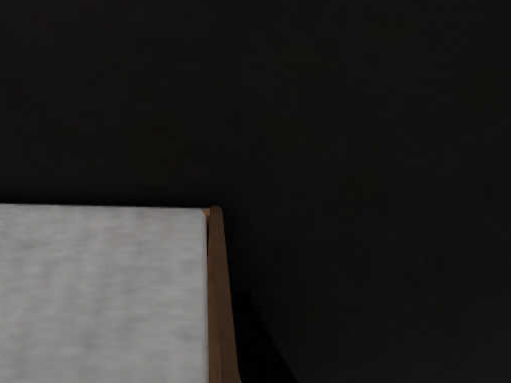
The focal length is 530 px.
1. Give the along-axis distance from the fingertip plane to the point at (491, 303). (Unit: cm)
Around 0.6 cm forward.
2. Report the horizontal and vertical correction that brings the gripper in line with the point at (461, 353). (Unit: cm)
Shift 7.0 cm right and 1.7 cm down.
3. what in-plane offset gets the end effector aligned with the point at (491, 303) in the wrist cam view
(Unit: cm)
Slide 7.2 cm right and 0.1 cm up.
